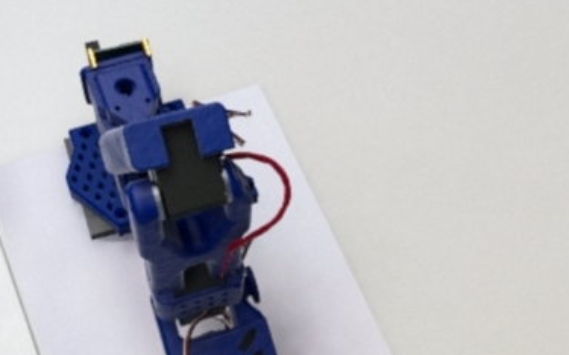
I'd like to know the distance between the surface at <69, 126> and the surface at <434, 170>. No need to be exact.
approximately 28 cm
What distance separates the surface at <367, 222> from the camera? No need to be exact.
approximately 72 cm
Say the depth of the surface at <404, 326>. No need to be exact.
approximately 68 cm
